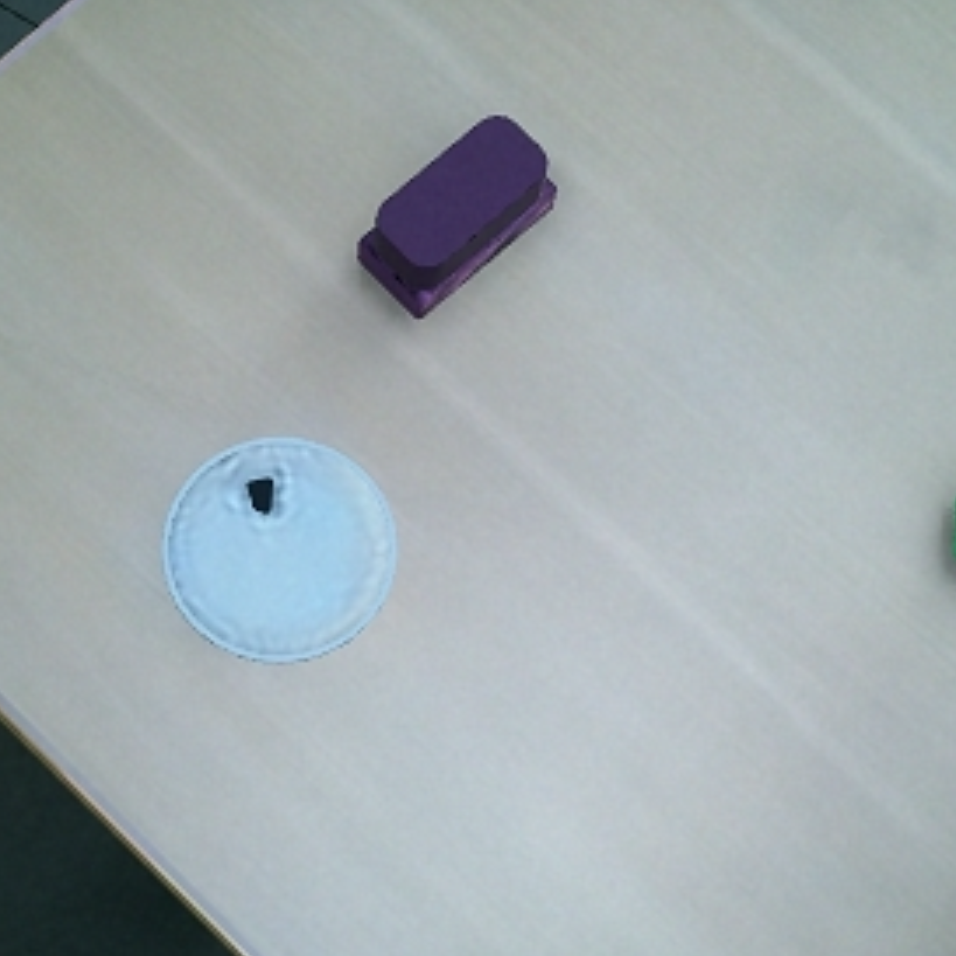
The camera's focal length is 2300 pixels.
What is the longest measurement of the purple block, in centimeters?
7.0 cm
width check, the purple block vs 8 cm: is it wider
(yes/no)
no
From the purple block at (467, 201), how far is the pale blue disc at (281, 548), in centimeters?
12.9 cm
Give your best guess for how wide the pale blue disc at (281, 548) is. Measure in centimeters.
7.1 cm
Please report the distance between the lens and the purple block. Measure in centimeters.
75.4 cm
